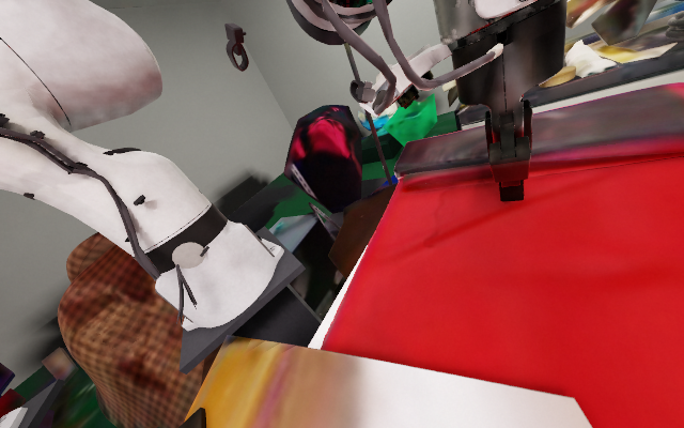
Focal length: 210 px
Q: What is the distance between the camera and the surface at (444, 393) (inches)? A rough figure will do.
A: It's roughly 5 inches from the lens.
Q: From this vantage point, how far off is the surface at (217, 344) (inches)? A rough figure will do.
A: Approximately 11 inches.
Q: Give me the direct distance from the surface at (438, 382) to the surface at (402, 308). Report lengths in inches. A rough figure will do.
A: 3 inches or so.
Q: From where this photo was taken, how far away is the surface at (428, 158) (inches)? A rough figure will do.
A: Looks like 15 inches.
